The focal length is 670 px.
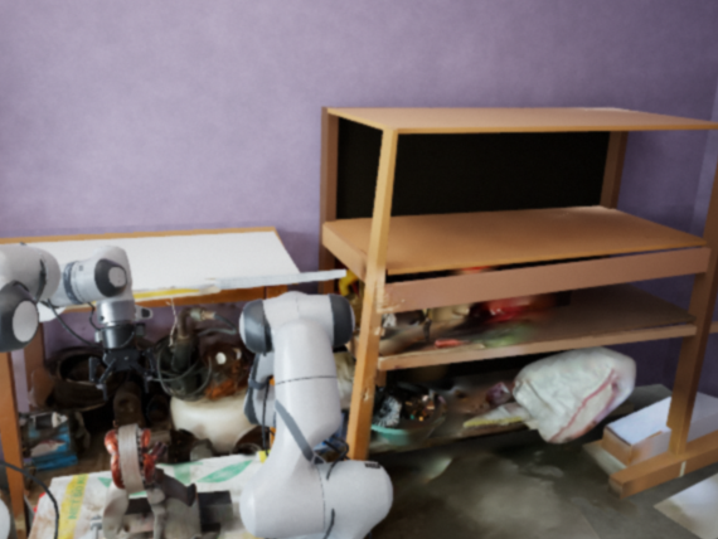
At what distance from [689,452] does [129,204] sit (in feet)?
7.140

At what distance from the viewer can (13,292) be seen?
1102 mm

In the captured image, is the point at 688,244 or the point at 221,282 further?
the point at 688,244

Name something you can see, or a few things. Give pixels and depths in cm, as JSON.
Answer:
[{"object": "bench vise", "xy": [165, 519], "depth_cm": 153.1}, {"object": "motor stator", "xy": [141, 474], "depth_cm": 147.2}, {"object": "white sack", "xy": [572, 396], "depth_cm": 244.9}]

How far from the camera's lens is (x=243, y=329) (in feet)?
4.101

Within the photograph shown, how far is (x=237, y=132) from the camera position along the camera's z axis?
2.243 metres

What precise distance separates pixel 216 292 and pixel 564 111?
1405 mm

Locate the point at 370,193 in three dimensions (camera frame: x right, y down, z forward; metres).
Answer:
(0.042, -0.269, 2.368)

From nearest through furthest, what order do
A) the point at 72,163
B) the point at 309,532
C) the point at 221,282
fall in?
the point at 309,532 < the point at 221,282 < the point at 72,163

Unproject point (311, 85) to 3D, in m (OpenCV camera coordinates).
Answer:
(-0.160, -0.624, 2.262)

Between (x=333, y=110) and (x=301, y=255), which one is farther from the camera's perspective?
(x=301, y=255)

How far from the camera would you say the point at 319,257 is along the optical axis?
2417 millimetres

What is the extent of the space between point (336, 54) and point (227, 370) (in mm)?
1108

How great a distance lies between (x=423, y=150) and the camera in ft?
7.822

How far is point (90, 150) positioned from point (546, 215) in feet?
5.295

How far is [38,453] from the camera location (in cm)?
197.2

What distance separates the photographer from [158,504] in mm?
1519

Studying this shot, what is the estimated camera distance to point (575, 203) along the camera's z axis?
8.764 ft
